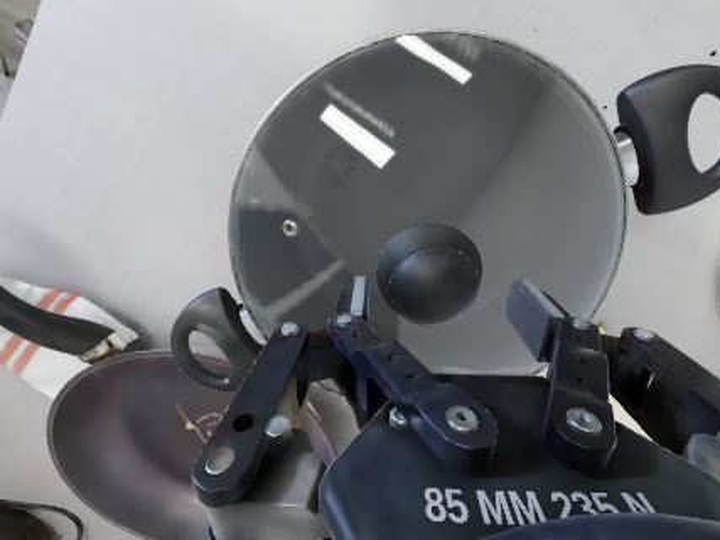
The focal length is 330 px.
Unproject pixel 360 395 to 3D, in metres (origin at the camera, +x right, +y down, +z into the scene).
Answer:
(0.000, 0.039, 0.101)

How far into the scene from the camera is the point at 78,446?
1.285ft

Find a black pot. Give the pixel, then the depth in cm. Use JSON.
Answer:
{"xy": [671, 97], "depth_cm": 16.6}

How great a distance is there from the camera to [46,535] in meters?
0.516

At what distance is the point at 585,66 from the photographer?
0.836ft

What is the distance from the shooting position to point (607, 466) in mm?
67

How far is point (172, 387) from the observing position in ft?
1.295

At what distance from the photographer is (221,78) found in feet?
0.909

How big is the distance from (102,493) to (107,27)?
19.34 inches

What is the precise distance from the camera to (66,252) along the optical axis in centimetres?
34.6

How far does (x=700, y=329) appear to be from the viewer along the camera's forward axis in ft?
1.101

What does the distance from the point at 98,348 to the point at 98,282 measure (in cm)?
7.1

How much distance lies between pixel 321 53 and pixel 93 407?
0.439 meters

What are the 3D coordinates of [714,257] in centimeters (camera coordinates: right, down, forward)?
(35.0, -1.2, 30.5)

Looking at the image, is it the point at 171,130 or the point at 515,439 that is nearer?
the point at 515,439

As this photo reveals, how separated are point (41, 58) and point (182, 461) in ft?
1.477

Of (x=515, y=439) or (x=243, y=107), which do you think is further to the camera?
(x=243, y=107)
